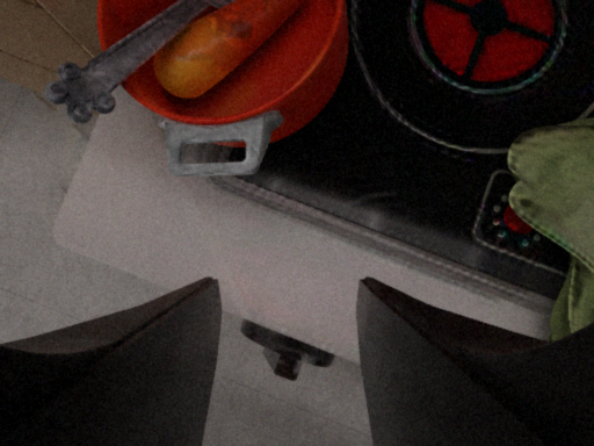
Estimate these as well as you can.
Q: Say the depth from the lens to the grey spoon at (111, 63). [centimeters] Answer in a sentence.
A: The grey spoon at (111, 63) appears at a camera distance of 19.4 cm.
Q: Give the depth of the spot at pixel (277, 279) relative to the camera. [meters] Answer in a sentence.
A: The estimated depth of the spot at pixel (277, 279) from the camera is 0.236 m.
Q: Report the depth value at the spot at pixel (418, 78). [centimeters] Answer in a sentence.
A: The spot at pixel (418, 78) is at a depth of 23.4 cm.
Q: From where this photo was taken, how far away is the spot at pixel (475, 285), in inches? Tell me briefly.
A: The spot at pixel (475, 285) sits 9.0 in from the camera.
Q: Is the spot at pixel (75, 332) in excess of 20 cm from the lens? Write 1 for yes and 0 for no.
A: 0
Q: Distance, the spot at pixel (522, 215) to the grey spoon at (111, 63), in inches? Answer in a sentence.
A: The direct distance between the spot at pixel (522, 215) and the grey spoon at (111, 63) works out to 6.0 in.
